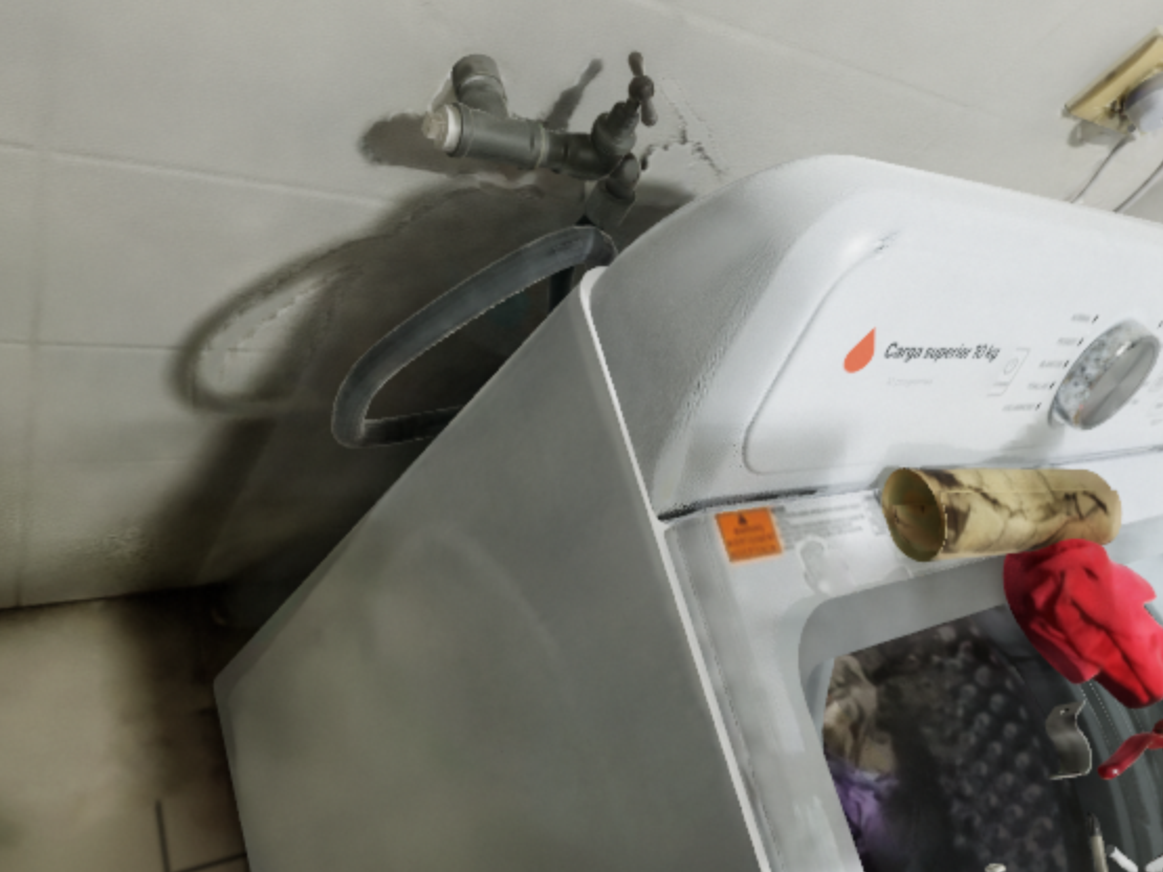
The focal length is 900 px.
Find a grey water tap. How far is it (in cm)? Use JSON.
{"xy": [617, 175], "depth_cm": 55.0}
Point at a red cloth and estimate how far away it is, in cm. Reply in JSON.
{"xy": [1117, 648], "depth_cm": 53.1}
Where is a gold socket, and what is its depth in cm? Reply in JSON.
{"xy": [1090, 105], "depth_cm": 73.3}
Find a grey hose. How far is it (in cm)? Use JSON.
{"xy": [405, 428], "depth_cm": 62.0}
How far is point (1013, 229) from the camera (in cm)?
41.6
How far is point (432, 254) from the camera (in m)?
0.670
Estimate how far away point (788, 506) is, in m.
0.438
